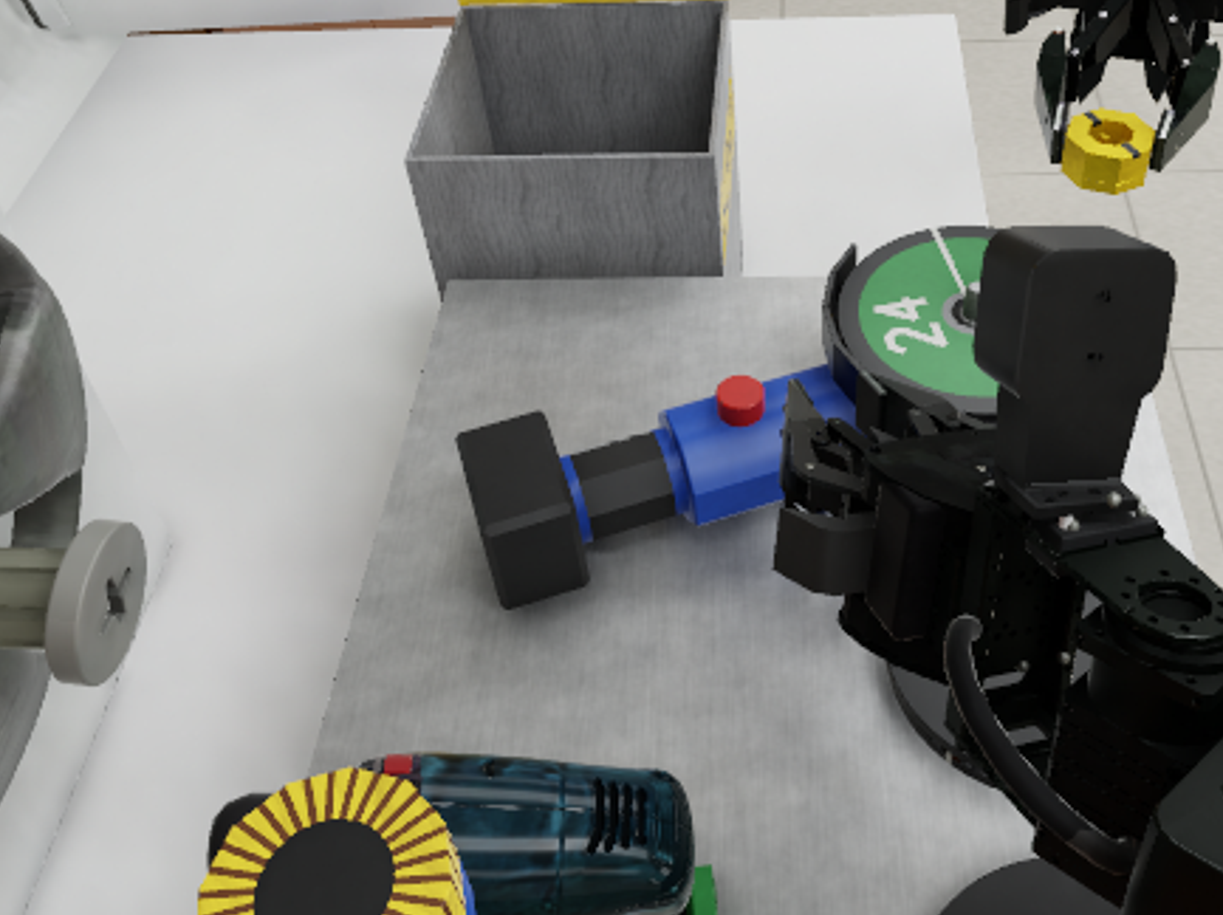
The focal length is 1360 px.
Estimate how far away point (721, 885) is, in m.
0.57
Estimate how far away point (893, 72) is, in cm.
127.5
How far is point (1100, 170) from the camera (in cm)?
67.8
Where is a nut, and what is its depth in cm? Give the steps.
Pixel: (1100, 139)
Endpoints: (1065, 142), (1148, 159)
Size in pixels = √((1148 - 1065)² + (159 - 142)²) = 85 px
Physical size ≈ 4.2 cm
Distance from the camera = focal length · physical size / size in pixels = 1360 · 4.2 / 85 = 67.2 cm
